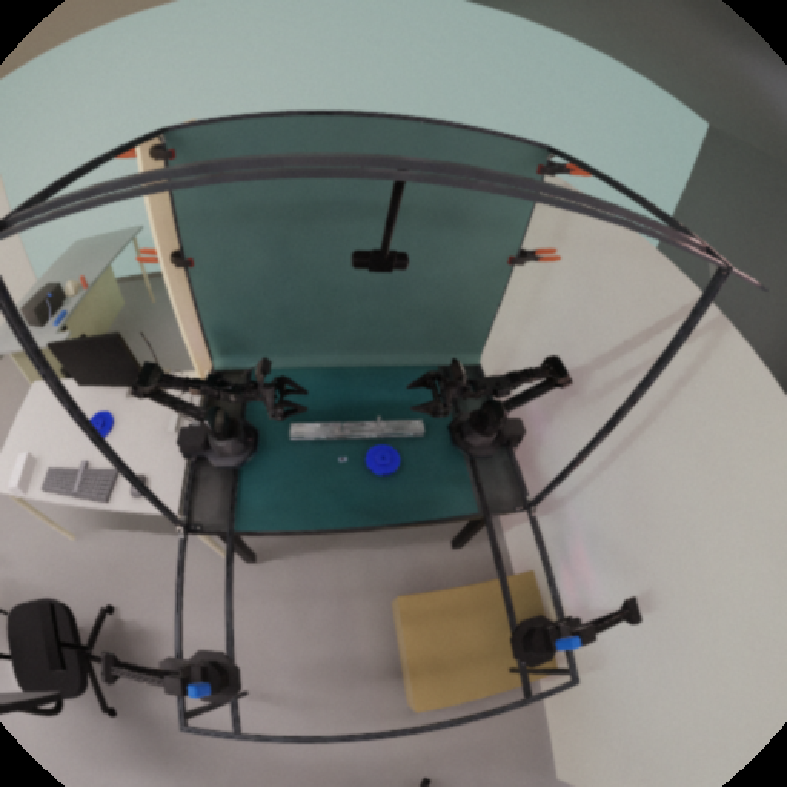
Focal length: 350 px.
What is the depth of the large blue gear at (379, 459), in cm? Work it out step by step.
Physical size ≈ 11.9 cm
Endpoints: (365, 459), (399, 459)
Size in pixels = 399 - 365 = 34 px
Depth = focal length · physical size / size in pixels = 350 · 11.9 / 34 = 122.5 cm
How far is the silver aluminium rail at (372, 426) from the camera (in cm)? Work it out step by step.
Physical size ≈ 49.8 cm
Endpoints: (290, 430), (423, 425)
Size in pixels = √((423 - 290)² + (430 - 425)²) = 133 px
Depth = focal length · physical size / size in pixels = 350 · 49.8 / 133 = 131.1 cm
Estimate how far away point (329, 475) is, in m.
1.182
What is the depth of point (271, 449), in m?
1.216
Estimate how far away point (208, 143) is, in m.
0.740
